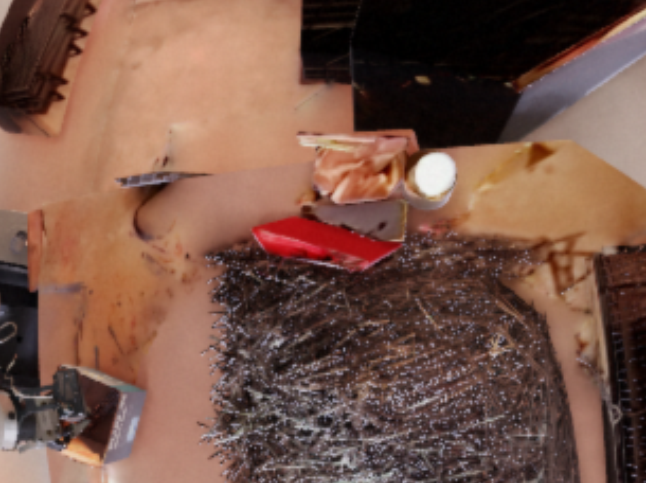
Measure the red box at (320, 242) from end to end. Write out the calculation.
Real size: about 23.2 cm
Edges: (252, 229), (387, 256)
Size in the image = sqrt((387 - 252)^2 + (256 - 229)^2) = 138 px
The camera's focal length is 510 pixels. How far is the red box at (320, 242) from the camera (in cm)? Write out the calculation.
Depth = focal length * real size / size in the image = 510 * 23.2 / 138 = 85.7 cm
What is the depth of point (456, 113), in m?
1.27
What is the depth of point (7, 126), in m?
1.38
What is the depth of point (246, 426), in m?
0.69
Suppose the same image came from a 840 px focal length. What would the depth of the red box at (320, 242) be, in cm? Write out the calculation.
Depth = focal length * real size / size in the image = 840 * 23.2 / 138 = 141.2 cm
